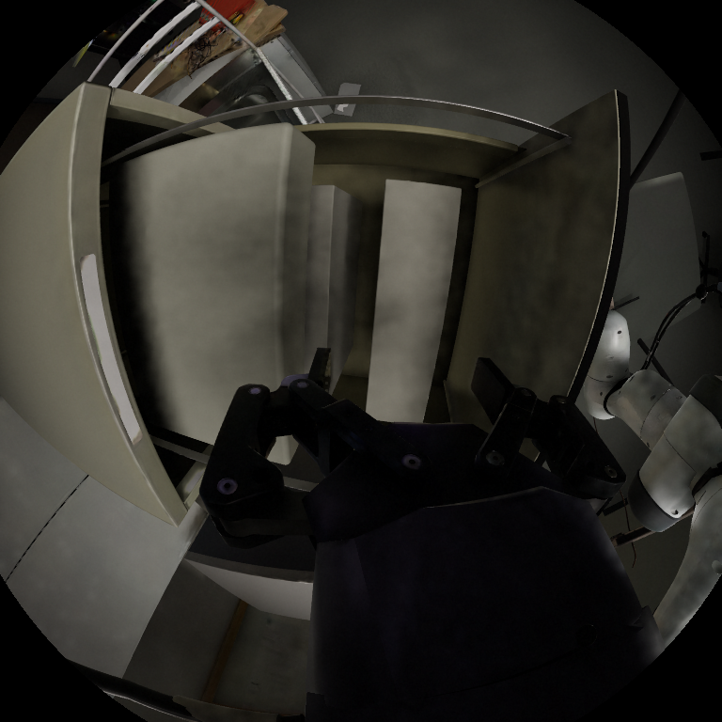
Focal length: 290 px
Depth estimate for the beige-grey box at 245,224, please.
Roughly 173mm from the viewpoint.

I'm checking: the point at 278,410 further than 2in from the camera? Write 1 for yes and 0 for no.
1

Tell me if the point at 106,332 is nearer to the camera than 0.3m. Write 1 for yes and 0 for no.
1

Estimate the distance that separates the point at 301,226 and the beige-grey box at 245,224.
I'd say 47mm.

